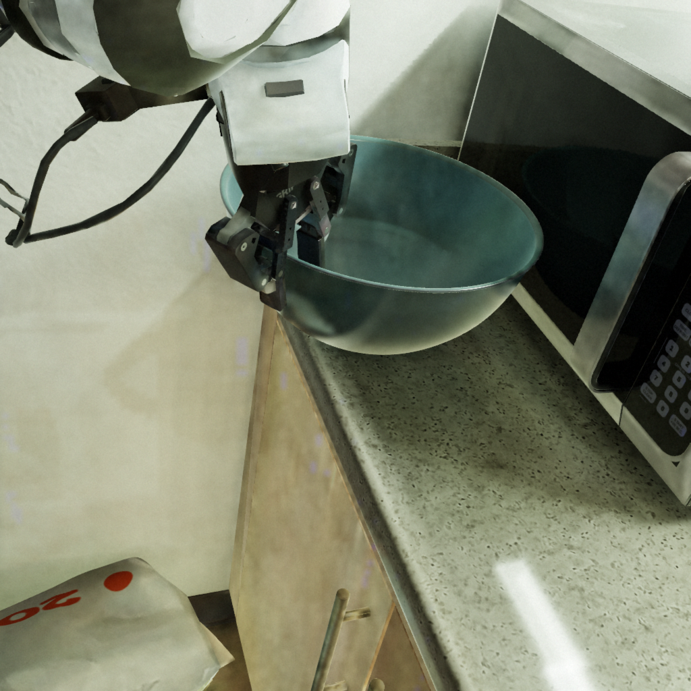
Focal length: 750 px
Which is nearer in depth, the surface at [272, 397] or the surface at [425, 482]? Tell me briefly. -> It looks like the surface at [425, 482] is nearer.
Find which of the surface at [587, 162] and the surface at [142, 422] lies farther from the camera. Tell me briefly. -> The surface at [142, 422] lies farther out.
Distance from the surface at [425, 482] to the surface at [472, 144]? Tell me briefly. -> 42.5cm or so.
